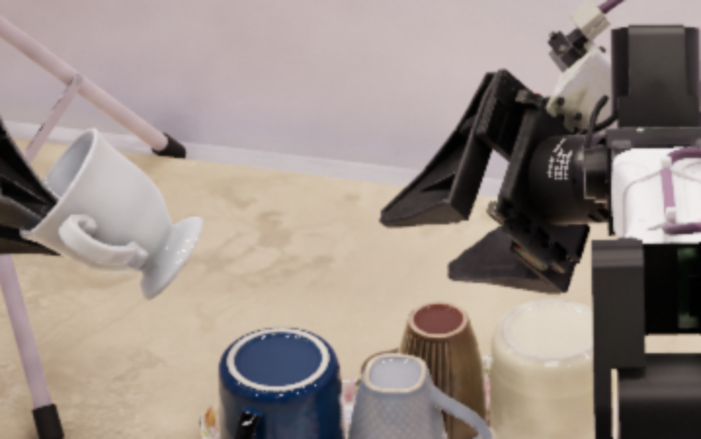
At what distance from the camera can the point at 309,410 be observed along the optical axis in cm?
303.1

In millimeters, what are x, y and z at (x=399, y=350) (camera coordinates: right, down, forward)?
(34, 91, 3093)

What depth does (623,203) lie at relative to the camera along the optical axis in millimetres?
2640

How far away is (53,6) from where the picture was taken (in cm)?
340.6

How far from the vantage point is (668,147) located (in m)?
2.76

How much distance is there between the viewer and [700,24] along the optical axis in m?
3.26

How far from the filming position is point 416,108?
3375mm

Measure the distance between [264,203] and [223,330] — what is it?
0.16 meters

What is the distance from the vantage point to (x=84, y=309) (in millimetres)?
3256

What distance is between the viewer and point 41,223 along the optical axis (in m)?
2.93

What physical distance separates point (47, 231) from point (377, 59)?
1.605 ft

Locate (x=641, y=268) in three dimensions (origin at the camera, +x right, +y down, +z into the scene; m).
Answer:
(0.163, 0.027, 2.502)

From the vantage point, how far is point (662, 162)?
103.53 inches

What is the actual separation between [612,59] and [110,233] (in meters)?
0.37

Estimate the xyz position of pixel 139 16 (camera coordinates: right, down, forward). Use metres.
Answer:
(-0.160, -0.154, 3.391)

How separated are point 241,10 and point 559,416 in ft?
1.58

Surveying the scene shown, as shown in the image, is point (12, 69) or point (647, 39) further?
point (12, 69)

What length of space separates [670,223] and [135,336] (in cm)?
77.9

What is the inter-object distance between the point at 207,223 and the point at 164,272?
0.38 m
